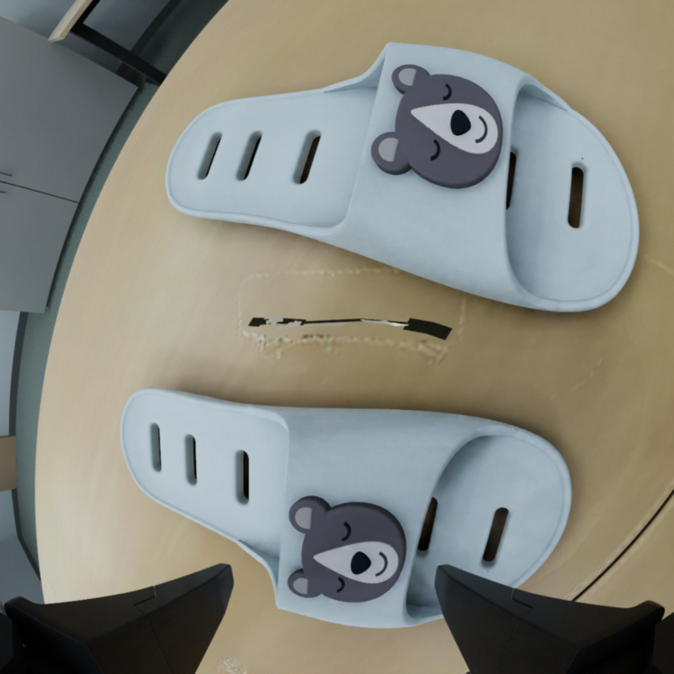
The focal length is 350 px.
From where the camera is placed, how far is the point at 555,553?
4.56 inches

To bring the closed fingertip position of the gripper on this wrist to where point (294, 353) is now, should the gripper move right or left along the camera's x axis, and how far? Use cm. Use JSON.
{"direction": "left", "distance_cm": 2.0}

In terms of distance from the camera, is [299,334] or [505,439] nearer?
[505,439]

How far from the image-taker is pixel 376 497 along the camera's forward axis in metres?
0.105

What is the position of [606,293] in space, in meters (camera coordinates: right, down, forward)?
(0.099, -0.016, 0.099)

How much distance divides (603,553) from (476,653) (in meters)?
0.098

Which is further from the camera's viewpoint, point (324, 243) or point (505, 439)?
point (324, 243)

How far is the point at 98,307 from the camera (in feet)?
0.829

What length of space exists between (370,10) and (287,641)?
1.425ft

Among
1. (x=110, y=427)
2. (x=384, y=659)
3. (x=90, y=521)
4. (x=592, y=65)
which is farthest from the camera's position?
(x=90, y=521)

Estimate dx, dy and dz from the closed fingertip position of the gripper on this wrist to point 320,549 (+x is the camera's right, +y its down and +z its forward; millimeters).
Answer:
(-5, -13, 2)

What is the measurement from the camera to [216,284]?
193 millimetres

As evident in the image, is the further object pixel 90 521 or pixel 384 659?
pixel 90 521

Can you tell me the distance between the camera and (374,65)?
119 millimetres

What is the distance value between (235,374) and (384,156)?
0.138 metres

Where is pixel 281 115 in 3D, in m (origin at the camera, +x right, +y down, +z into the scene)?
(-0.030, -0.121, 0.160)

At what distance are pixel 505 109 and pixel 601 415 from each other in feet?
0.414

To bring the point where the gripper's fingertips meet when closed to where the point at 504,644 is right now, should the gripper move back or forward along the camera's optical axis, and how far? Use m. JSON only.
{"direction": "back", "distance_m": 0.049}

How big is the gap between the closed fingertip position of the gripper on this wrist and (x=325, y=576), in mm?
3

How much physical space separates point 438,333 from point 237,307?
0.357ft

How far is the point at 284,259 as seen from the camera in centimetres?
17.5

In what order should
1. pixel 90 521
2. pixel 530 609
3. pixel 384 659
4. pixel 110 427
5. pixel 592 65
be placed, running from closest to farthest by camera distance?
1. pixel 530 609
2. pixel 592 65
3. pixel 384 659
4. pixel 110 427
5. pixel 90 521

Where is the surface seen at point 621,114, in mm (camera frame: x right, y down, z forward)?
(141, -110, 104)

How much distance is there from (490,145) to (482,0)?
0.160 meters

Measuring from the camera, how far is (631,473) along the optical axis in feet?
0.343

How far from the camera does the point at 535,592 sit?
0.384ft

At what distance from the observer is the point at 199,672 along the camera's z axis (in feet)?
0.708
